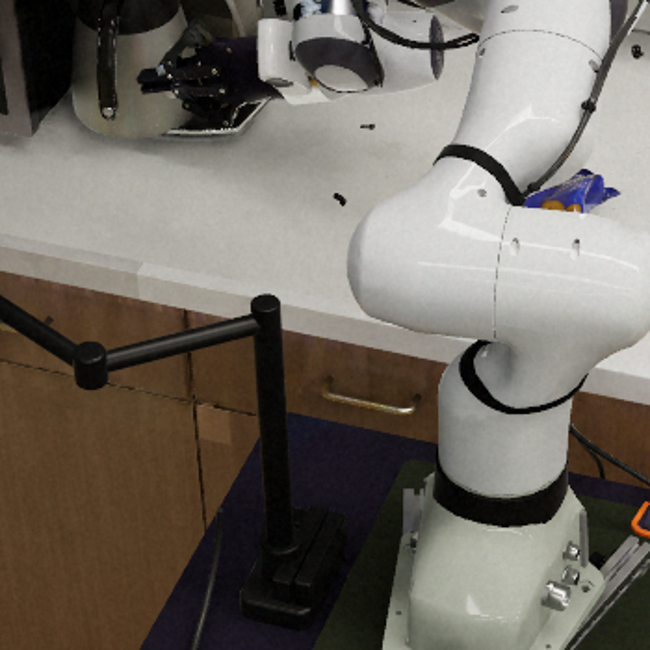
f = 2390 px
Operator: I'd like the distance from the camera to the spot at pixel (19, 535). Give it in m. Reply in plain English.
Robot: The camera is 3.00 m from the spot at pixel (19, 535).
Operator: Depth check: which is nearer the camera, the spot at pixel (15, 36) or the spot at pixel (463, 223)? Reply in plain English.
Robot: The spot at pixel (463, 223) is closer.
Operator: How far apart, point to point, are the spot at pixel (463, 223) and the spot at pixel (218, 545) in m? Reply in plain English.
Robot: It's about 0.43 m.
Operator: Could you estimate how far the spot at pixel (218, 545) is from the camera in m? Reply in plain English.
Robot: Approximately 2.13 m.
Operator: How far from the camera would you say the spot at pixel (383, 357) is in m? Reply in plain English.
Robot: The camera is 2.59 m from the spot at pixel (383, 357).
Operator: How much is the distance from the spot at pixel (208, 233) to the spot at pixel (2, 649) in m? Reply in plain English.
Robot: roughly 0.78 m
